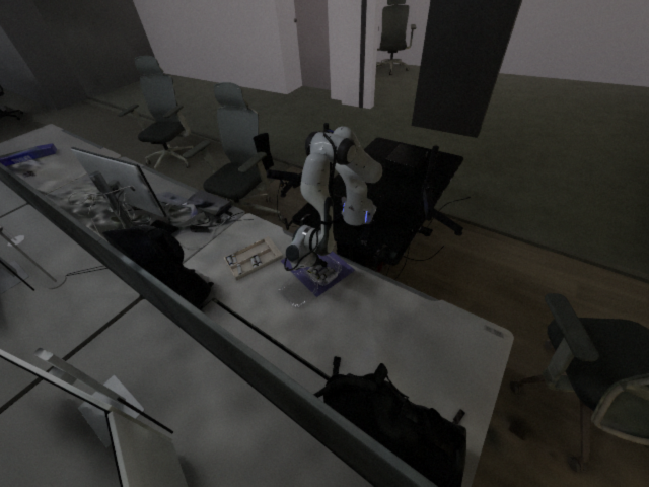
Operator: The chair @ (645, 395) and the monitor @ (145, 199): which is further from the camera?
Robot: the monitor
Operator: For my depth test, please say which of point (542, 369) and the clear plastic box @ (293, 294) is the farther object.
Robot: point (542, 369)
Operator: Taking depth into account, what's the distance between the beige compartment tray @ (272, 256) and the monitor @ (145, 199)?
Robot: about 0.88 m
Operator: What distance separates the clear plastic box @ (293, 294) from the chair @ (645, 395)?
Robot: about 1.43 m
Operator: Is point (507, 339) nearer the camera than the beige compartment tray @ (272, 256), or is it the reverse?
Robot: point (507, 339)
Operator: Which object, point (421, 88) or point (290, 326), has more distance to the camera?
Robot: point (421, 88)
Operator: Find the distance between point (438, 266) and the camera.
Robot: about 2.52 m
Operator: Pick the farther one: point (446, 242) or point (336, 159).
Robot: point (446, 242)
